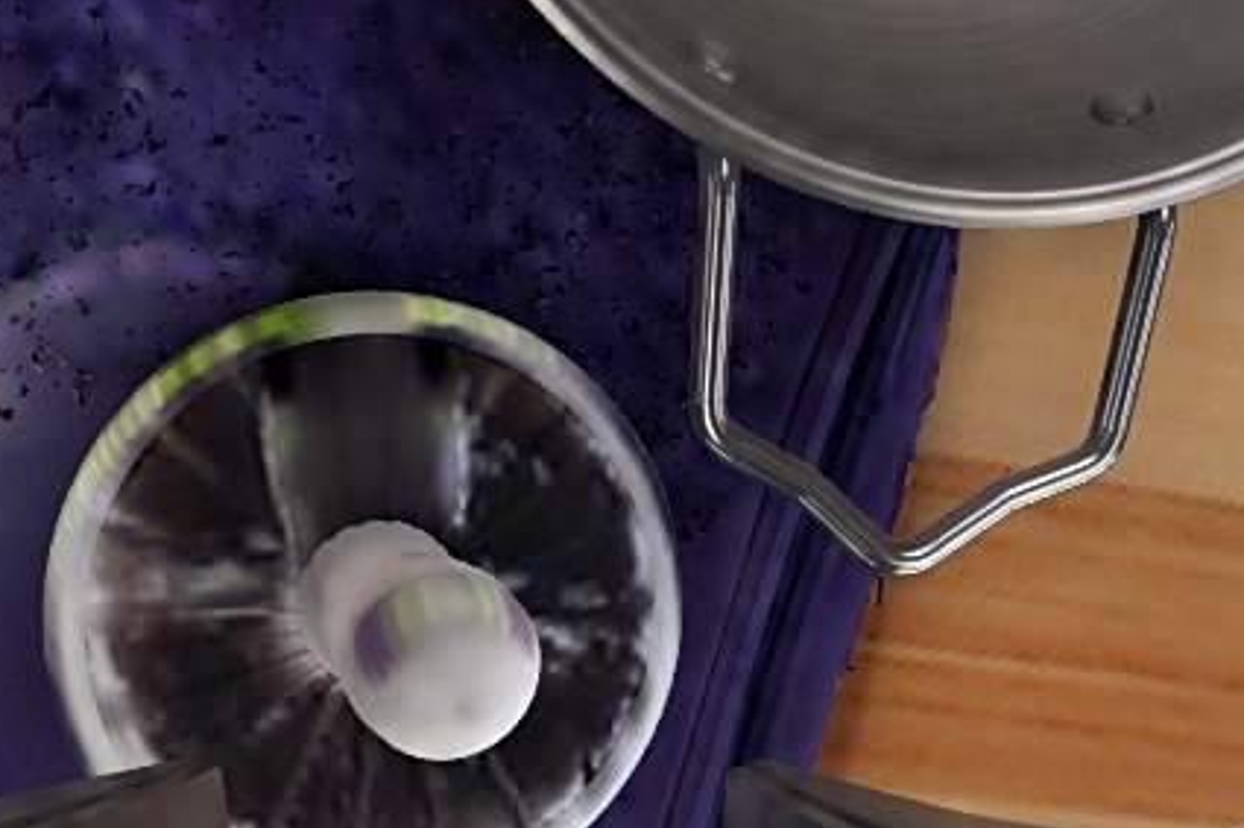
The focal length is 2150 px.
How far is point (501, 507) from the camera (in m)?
0.16
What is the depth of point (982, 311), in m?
0.19
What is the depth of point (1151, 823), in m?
0.21
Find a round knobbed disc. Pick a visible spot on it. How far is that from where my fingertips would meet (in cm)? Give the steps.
Where the fingertips would meet: pixel (476, 823), depth ≈ 12.8 cm
Round knobbed disc: pixel (358, 566), depth ≈ 14.8 cm
Forward = object depth - fingertip depth = 14.8 - 12.8 = 2.0 cm
Right of the fingertips ≈ -0.9 cm
Down from the fingertips ≈ -1.6 cm
Total distance = √(forward² + right² + down²) = √(2.0² + (-0.9)² + (-1.6)²) = 2.7 cm
